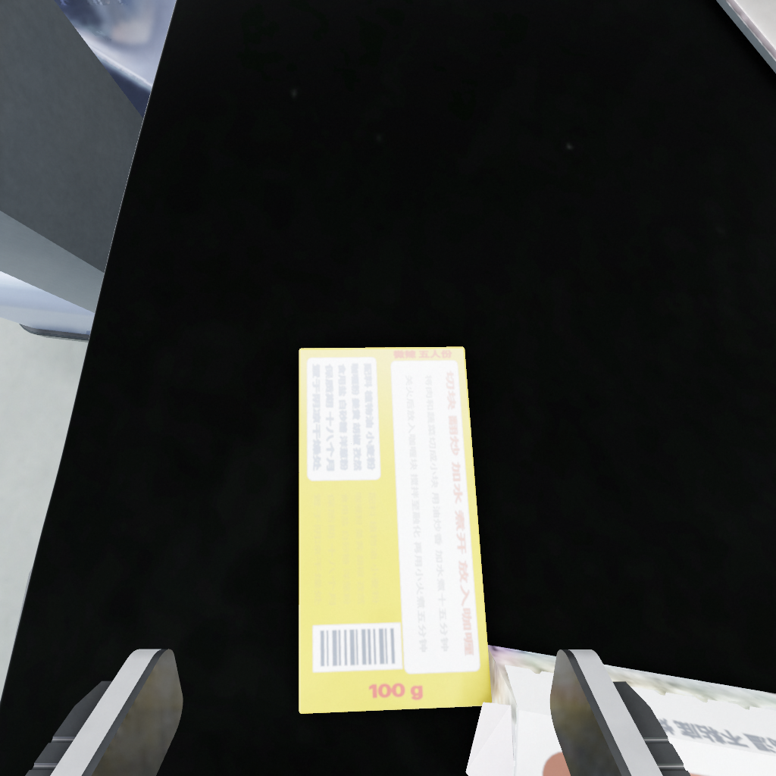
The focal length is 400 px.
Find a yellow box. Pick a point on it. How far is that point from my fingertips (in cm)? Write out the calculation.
Where the fingertips would meet: at (366, 653), depth: about 9.7 cm
Yellow box: at (411, 614), depth: about 16.4 cm
Ahead = object depth - fingertip depth = 16.4 - 9.7 = 6.7 cm
Right of the fingertips: about 1.4 cm
Down from the fingertips: about 2.8 cm
Total distance = sqrt(ahead^2 + right^2 + down^2) = sqrt(6.7^2 + 1.4^2 + 2.8^2) = 7.4 cm
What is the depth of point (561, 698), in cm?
8.7
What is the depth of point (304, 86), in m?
0.216
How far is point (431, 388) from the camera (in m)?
0.177
